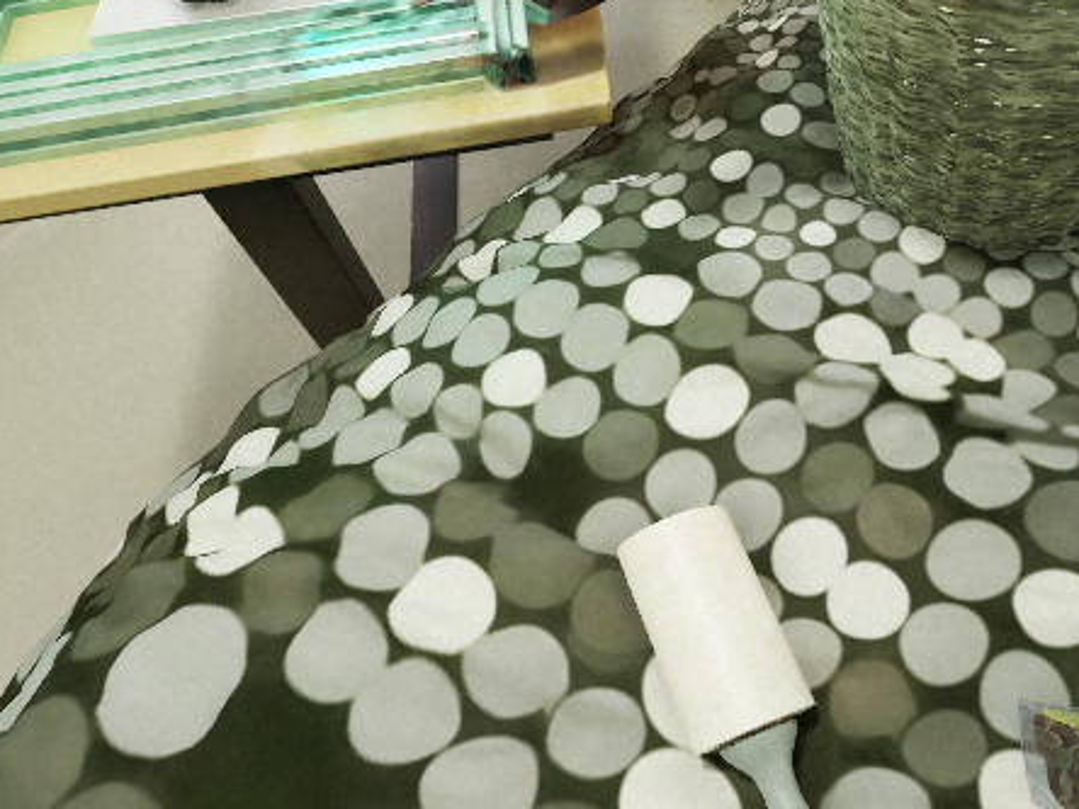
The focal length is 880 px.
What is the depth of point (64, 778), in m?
0.457
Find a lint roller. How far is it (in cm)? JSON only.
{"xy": [735, 686], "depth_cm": 39.5}
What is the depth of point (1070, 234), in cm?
57.8
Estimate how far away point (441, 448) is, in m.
0.534
